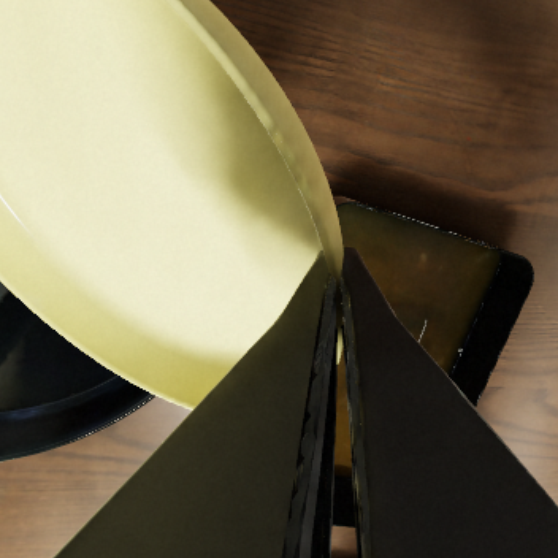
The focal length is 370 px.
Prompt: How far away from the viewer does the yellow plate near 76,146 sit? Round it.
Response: 13 centimetres

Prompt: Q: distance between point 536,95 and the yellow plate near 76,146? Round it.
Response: 33 centimetres

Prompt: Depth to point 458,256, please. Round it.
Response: 31 centimetres

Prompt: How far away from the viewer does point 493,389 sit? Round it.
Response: 39 centimetres

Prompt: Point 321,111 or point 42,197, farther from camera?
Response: Point 321,111

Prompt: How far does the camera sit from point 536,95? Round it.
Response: 25 centimetres

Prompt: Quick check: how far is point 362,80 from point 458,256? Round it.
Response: 17 centimetres

